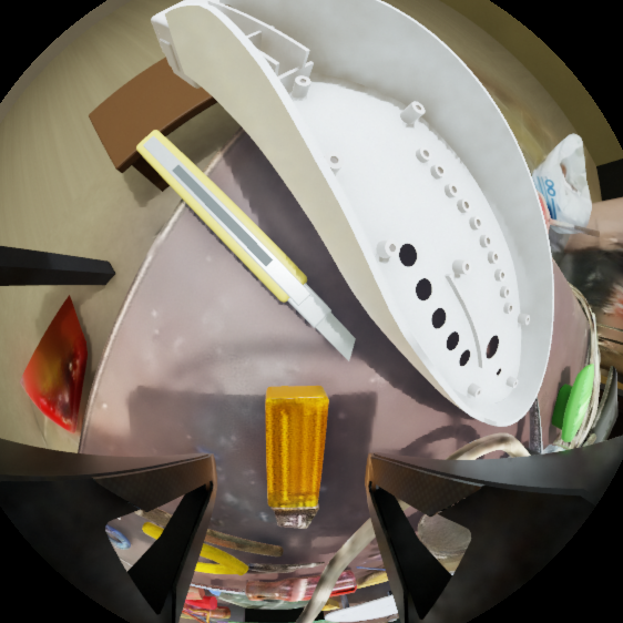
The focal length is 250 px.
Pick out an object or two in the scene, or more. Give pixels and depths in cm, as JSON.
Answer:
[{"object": "red handled screwdriver", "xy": [293, 585], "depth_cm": 10.2}, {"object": "white plastic housing", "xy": [406, 144], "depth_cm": 7.4}, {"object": "yellow handled cutting pliers", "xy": [236, 567], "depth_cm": 8.3}, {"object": "brown stick", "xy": [261, 548], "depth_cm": 9.5}, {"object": "long white cable", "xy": [348, 553], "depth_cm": 7.0}, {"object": "yellow utility knife", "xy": [283, 278], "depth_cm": 8.6}]

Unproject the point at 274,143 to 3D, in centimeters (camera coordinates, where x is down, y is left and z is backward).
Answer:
(-4.2, 0.9, -5.1)

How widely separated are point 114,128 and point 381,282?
0.543m

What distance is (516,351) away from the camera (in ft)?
0.368

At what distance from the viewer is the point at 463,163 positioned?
82 mm

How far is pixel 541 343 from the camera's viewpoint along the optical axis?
0.099 meters

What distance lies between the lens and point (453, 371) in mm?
98

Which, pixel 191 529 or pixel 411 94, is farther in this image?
pixel 411 94

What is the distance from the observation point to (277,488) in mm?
90

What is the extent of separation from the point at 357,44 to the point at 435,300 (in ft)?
0.345

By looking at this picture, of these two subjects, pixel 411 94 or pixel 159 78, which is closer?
pixel 411 94

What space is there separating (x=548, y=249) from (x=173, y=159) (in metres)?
0.168

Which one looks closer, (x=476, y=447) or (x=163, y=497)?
(x=163, y=497)

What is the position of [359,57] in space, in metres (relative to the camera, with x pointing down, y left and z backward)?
(-0.098, -0.021, -0.058)

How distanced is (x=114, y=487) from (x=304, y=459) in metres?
0.080

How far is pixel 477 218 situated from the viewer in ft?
0.275

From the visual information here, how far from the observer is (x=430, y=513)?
3.2 centimetres

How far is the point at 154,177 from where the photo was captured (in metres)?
0.402
